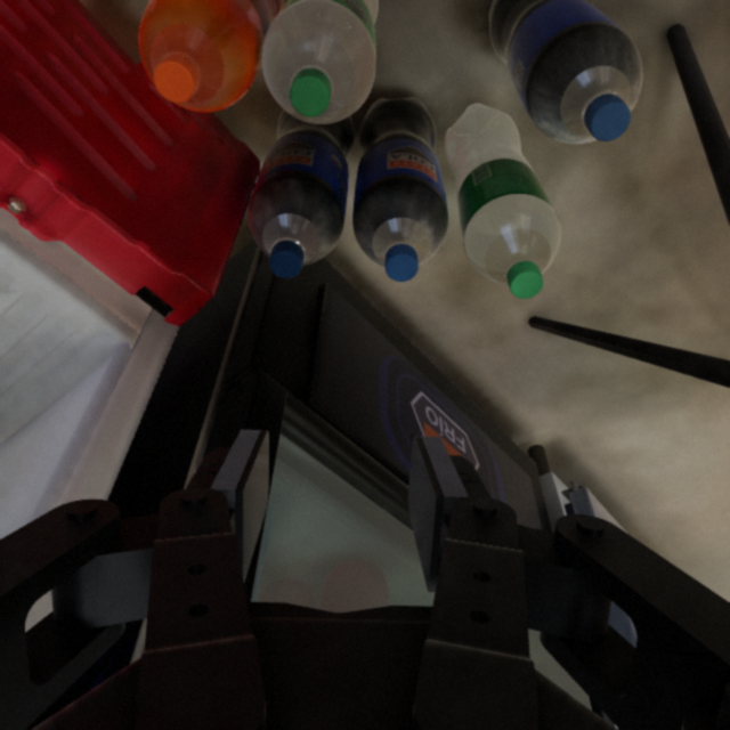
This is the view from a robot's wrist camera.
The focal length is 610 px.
Quick one: pixel [238, 642] nearer the lens than the large cola bottle near [300, 183]? (Y/N) Y
Quick one: the green capped clear bottle near [494, 191] nearer the lens than pixel [259, 671]? (Y/N) N
Quick one: pixel [410, 135] nearer the lens than pixel [383, 631]? (Y/N) N
Quick one: pixel [145, 295] nearer the lens than pixel [242, 114]? (Y/N) Y
From where this photo was taken, how far away is pixel [535, 406]? [inches] Round it. Tell me briefly. About 44 inches from the camera.
How far do you reckon the large cola bottle near [300, 183] is from the green capped clear bottle near [494, 191]? [inches] Round it. Tell me briefly. Around 7 inches, point to point.
